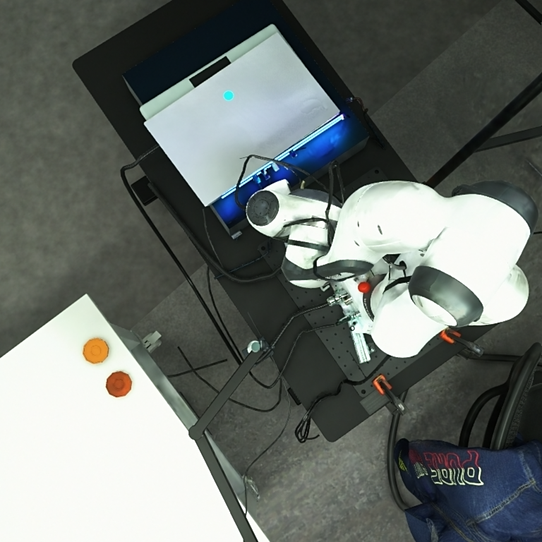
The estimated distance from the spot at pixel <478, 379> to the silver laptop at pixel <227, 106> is 4.6 ft.
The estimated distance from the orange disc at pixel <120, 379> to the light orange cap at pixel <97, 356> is 0.3 ft.
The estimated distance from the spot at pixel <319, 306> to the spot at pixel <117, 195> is 3.9 ft.
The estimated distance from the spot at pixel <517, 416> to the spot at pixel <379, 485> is 3.2 ft.
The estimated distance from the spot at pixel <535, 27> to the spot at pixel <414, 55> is 1.6 ft.
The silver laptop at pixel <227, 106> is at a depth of 4.9 ft.
